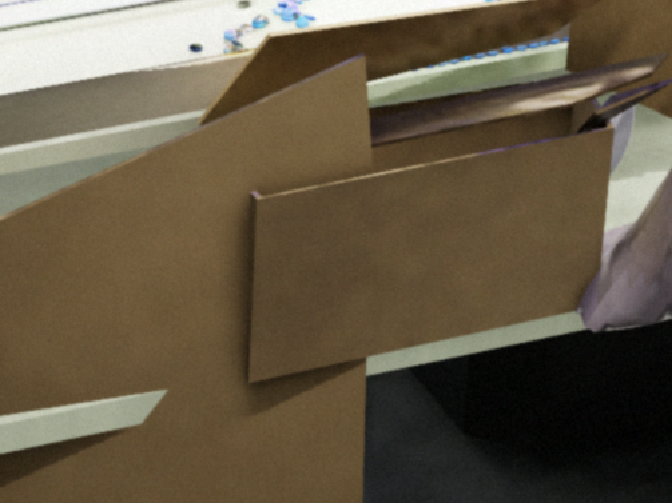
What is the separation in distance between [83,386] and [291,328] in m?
0.182

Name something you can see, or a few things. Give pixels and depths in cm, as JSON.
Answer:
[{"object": "large open carton", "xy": [476, 231], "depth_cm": 354.2}, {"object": "conveyor rail", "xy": [54, 2], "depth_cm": 378.9}]

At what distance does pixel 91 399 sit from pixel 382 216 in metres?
0.286

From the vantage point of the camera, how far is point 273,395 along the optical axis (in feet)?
11.660

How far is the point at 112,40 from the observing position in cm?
374.2

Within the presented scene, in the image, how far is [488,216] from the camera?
11.609 feet

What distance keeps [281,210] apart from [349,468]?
29.1 centimetres

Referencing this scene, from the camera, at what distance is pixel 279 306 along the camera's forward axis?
11.467 feet

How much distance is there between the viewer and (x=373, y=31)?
3.578 m

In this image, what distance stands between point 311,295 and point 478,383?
1049mm

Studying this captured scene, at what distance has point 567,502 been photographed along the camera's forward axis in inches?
178.51

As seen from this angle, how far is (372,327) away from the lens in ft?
11.650

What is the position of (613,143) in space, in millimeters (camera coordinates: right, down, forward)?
(244, -95, 3687)

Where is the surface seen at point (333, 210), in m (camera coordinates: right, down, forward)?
(-0.002, -0.034, 3.463)

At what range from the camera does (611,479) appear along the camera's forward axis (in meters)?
4.572
